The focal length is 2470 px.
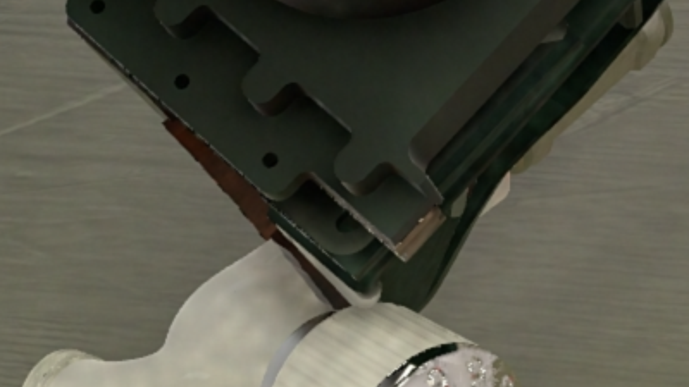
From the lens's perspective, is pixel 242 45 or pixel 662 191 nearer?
pixel 242 45

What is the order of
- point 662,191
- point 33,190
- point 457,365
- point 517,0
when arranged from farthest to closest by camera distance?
point 33,190, point 662,191, point 457,365, point 517,0

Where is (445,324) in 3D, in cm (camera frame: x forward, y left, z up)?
(50.5, -2.1, -2.7)

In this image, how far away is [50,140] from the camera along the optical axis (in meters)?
0.577

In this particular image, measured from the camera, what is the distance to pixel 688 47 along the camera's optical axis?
1.840 feet

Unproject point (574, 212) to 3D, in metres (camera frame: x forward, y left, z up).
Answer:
(0.524, -0.049, -0.004)

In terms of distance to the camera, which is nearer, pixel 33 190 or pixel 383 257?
pixel 383 257

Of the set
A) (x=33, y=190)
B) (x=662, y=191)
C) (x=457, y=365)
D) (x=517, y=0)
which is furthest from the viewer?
(x=33, y=190)

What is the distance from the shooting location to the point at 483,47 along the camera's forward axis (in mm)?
356

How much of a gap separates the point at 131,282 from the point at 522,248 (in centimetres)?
8.5

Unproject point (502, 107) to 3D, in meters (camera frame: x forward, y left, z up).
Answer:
(0.375, -0.024, 0.013)

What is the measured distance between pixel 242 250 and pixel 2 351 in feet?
0.181

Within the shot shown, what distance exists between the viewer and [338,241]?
371 mm

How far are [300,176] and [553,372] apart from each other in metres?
0.138

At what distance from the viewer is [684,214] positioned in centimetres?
51.7

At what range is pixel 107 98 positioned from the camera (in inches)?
23.07

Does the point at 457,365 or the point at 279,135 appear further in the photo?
the point at 457,365

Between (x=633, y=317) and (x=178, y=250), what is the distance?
0.104m

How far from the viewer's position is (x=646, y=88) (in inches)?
21.73

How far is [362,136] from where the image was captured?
0.356m

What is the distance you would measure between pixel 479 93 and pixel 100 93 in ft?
0.787

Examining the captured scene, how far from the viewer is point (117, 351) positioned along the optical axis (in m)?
0.516

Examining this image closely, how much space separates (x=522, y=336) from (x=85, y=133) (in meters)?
0.132
